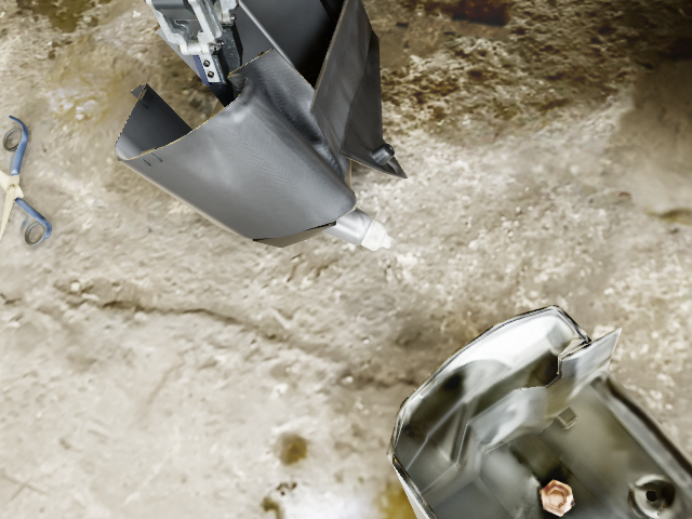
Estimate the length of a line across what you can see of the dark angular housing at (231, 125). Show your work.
Actual size ≈ 23.1 cm
Edges: (124, 125), (382, 125)
Apparent size = 382 − 124 = 258 px
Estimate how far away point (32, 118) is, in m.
0.831
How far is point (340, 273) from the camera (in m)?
0.669
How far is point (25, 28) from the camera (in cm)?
90.0
